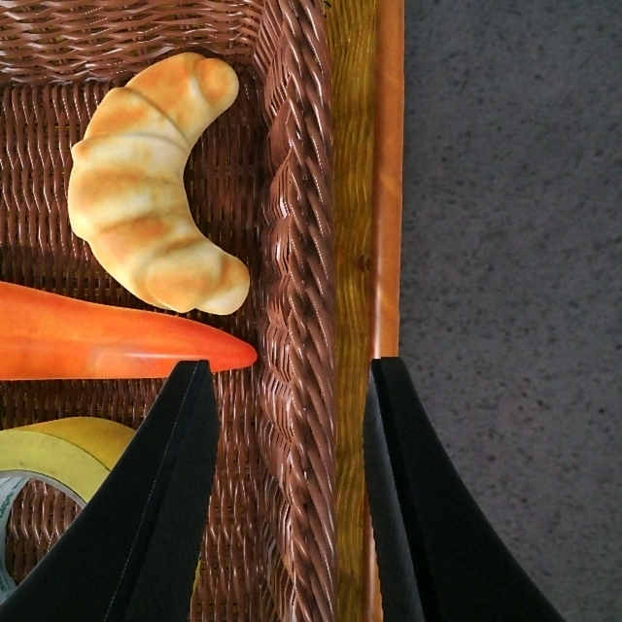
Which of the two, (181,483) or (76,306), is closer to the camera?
(181,483)

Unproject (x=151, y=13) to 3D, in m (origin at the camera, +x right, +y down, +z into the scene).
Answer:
(-0.067, -0.124, 0.257)

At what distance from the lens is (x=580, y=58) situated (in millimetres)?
266

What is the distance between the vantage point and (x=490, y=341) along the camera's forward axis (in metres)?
0.265

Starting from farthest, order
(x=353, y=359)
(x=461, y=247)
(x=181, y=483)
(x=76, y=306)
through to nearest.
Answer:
(x=461, y=247), (x=76, y=306), (x=353, y=359), (x=181, y=483)

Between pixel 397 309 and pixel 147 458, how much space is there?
0.437ft

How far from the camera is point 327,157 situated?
0.209 m

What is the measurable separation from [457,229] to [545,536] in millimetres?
135

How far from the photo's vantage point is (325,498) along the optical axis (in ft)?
0.664

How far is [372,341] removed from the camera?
211 mm

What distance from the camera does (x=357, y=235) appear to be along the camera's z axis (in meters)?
0.229

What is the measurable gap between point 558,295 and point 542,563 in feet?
0.367

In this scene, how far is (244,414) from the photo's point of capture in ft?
0.877

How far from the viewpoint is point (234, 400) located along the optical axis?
0.265m

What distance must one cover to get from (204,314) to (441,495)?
198 mm

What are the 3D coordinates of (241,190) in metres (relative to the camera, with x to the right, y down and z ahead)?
(-0.031, -0.053, 0.271)

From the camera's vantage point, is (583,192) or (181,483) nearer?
(181,483)
